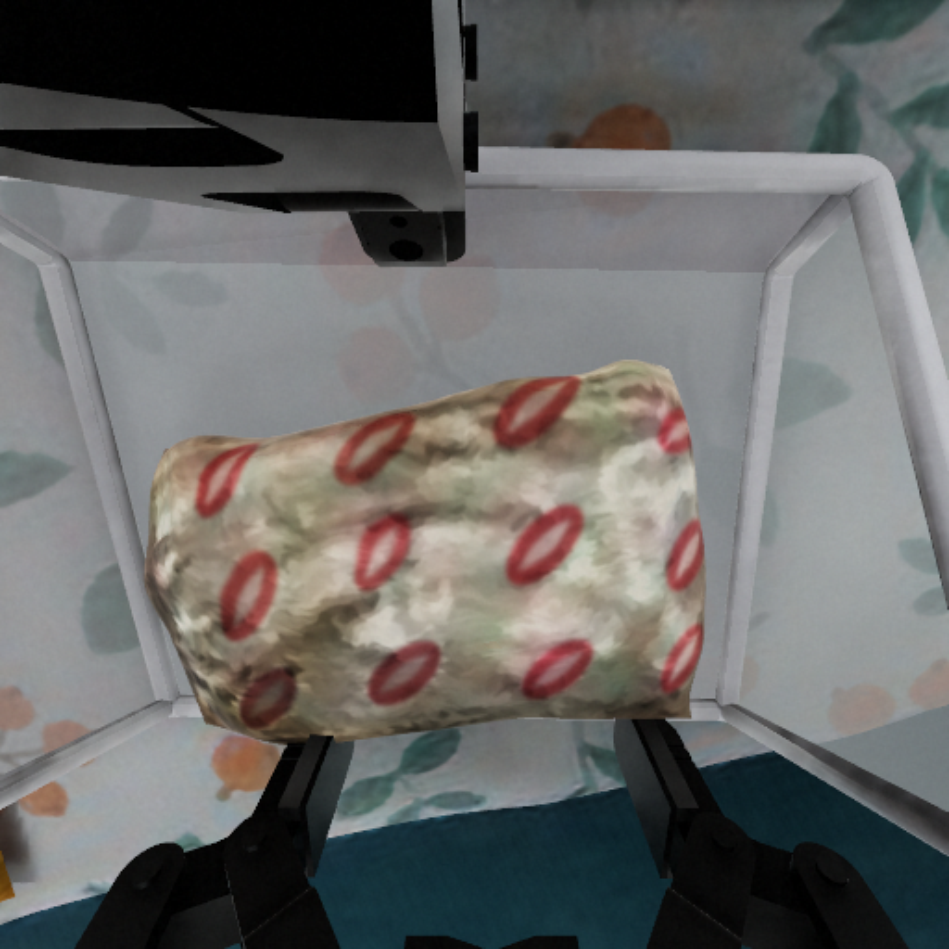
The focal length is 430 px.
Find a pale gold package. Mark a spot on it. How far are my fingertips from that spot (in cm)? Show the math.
Where the fingertips would meet: at (483, 705), depth ≈ 14.3 cm
Pale gold package: at (375, 588), depth ≈ 10.4 cm
Ahead = object depth − fingertip depth = 10.4 − 14.3 = -3.9 cm
Right of the fingertips ≈ -2.7 cm
Down from the fingertips ≈ -4.9 cm
Distance = √(ahead² + right² + down²) = √((-3.9)² + (-2.7)² + (-4.9)²) = 6.8 cm
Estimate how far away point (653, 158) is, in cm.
8.2
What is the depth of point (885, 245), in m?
0.081
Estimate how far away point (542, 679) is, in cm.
11.2
